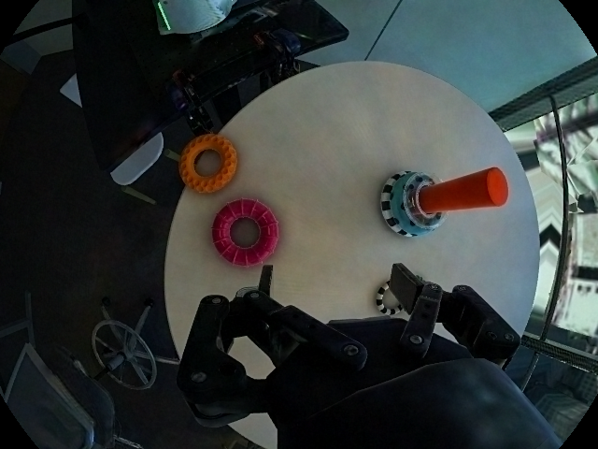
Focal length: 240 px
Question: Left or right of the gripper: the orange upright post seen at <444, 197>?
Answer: right

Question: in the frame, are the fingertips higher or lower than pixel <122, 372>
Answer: higher

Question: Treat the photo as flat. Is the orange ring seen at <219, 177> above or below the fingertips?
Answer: above

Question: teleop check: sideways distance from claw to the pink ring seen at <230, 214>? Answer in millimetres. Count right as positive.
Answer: -109

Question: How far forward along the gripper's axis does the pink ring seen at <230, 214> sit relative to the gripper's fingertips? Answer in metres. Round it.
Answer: 0.15

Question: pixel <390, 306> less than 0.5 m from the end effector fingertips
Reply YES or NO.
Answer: YES

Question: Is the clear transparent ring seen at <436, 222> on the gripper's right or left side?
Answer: right

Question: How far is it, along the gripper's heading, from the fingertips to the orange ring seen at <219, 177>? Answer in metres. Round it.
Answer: 0.16

